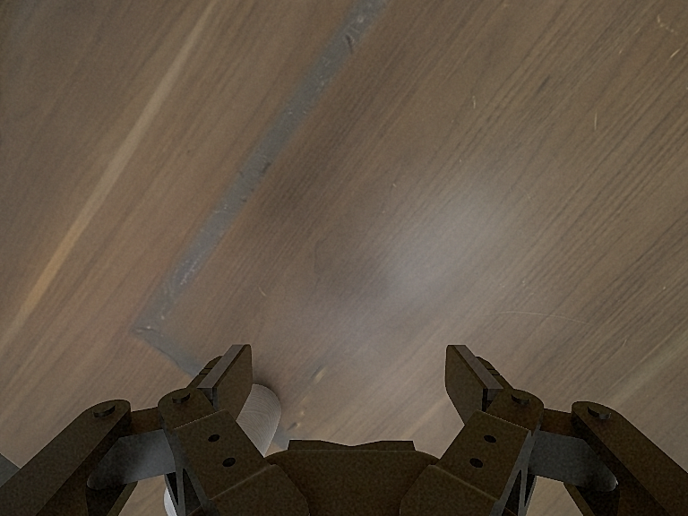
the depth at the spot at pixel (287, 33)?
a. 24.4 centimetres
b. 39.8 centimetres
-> a
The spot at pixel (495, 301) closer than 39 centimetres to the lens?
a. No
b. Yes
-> b
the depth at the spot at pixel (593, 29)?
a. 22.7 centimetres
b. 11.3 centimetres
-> a
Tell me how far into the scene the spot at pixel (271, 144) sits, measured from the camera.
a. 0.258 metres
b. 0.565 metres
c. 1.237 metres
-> a
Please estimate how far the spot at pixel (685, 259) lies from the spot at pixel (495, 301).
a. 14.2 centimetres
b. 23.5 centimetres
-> a
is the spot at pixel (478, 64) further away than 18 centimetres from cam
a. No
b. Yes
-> b
